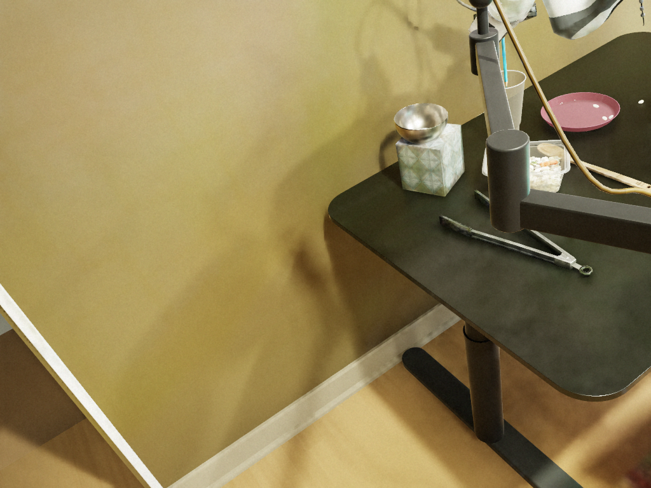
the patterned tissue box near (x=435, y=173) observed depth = 1.32m.
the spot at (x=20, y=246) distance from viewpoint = 1.10m.
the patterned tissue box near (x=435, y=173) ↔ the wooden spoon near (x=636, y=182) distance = 0.42m.
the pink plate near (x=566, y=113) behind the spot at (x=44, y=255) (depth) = 0.37m.
